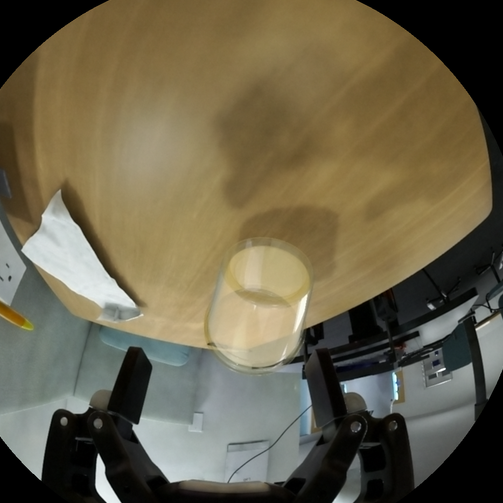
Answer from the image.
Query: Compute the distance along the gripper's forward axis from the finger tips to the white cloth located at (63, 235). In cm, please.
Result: Approximately 6.6 centimeters.
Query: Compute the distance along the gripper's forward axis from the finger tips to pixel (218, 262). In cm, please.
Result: Approximately 8.4 centimeters.
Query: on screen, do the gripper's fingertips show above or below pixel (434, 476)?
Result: In the photo, the gripper's fingertips are above pixel (434, 476).
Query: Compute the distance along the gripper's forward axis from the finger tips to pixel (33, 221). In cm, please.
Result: Approximately 6.6 centimeters.
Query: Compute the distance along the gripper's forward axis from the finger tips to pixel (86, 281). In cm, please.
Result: Approximately 9.0 centimeters.
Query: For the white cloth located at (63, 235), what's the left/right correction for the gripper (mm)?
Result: 155 millimeters left or so.
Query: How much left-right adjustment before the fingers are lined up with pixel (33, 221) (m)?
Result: 0.199 meters left.
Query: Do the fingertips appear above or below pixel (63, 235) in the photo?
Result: The fingertips appear below pixel (63, 235) in the photo.
